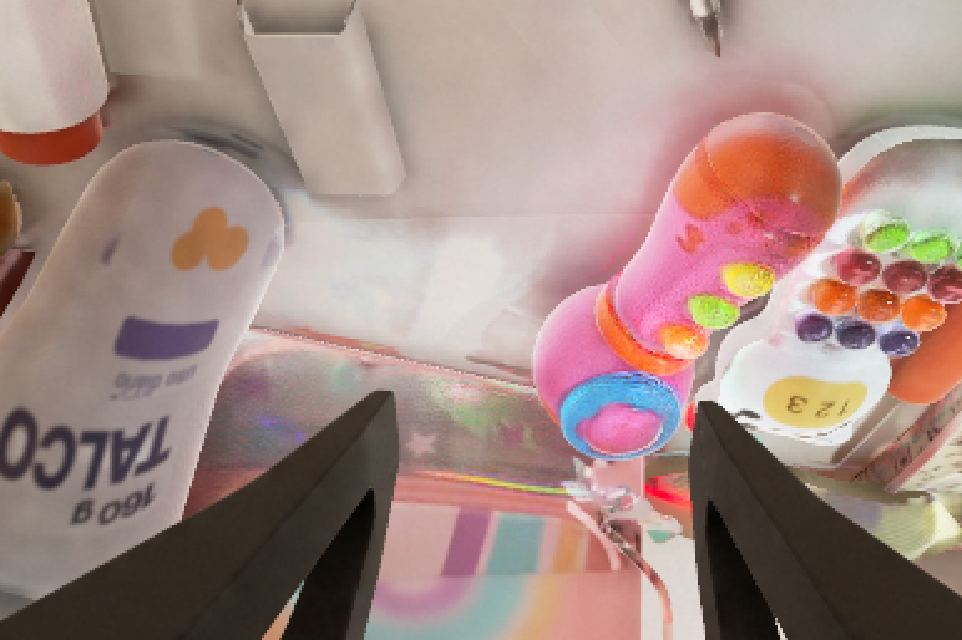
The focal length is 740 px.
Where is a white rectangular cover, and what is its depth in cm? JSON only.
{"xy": [342, 158], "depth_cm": 24.6}
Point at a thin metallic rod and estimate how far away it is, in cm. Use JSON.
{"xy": [709, 8], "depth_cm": 19.9}
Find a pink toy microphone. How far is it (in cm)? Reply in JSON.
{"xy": [706, 230], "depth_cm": 21.7}
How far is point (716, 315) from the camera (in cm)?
23.1
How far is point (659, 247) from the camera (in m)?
0.236
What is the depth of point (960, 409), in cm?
33.7
